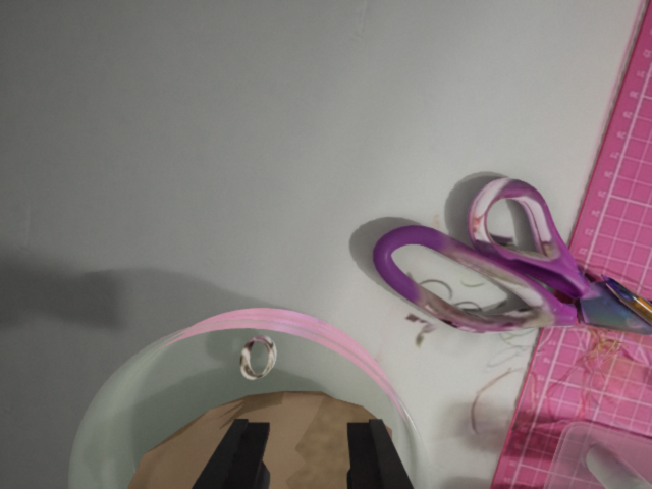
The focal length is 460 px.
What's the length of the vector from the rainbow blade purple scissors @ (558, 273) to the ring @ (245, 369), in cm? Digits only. 16
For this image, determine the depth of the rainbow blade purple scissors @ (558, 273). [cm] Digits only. 22
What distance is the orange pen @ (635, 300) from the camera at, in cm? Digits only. 22
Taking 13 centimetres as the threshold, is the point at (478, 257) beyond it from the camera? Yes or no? yes
